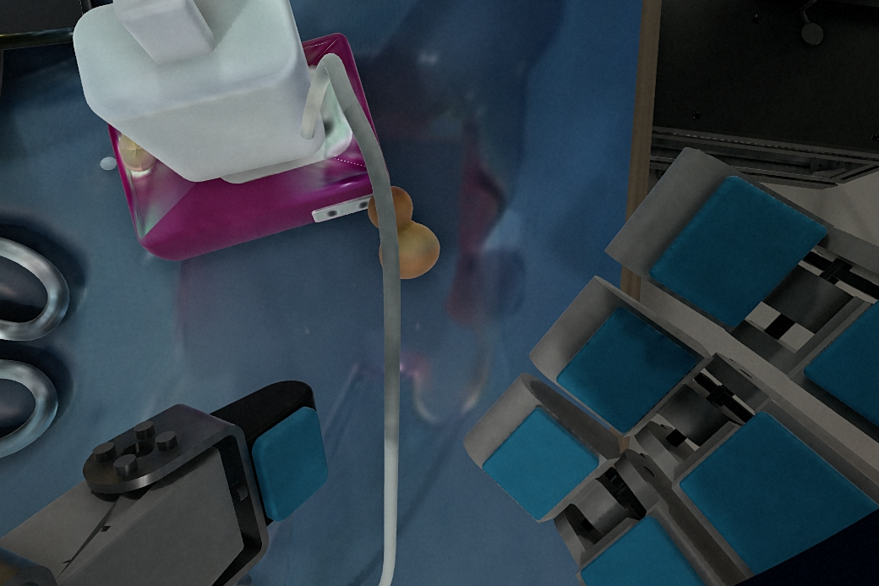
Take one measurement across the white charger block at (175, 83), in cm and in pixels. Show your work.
True span ≈ 5.5 cm
Endpoints: (88, 104), (304, 53)
Apparent span = sqrt((304 - 88)^2 + (104 - 53)^2) = 222 px
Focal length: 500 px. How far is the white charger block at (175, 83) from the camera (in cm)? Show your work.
Distance = focal length * true span / apparent span = 500 * 5.5 / 222 = 12.4 cm
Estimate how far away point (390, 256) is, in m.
0.093
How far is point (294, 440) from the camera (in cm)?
11.3
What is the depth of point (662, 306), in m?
0.972
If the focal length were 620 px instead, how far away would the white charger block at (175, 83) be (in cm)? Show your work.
Distance = focal length * true span / apparent span = 620 * 5.5 / 222 = 15.4 cm
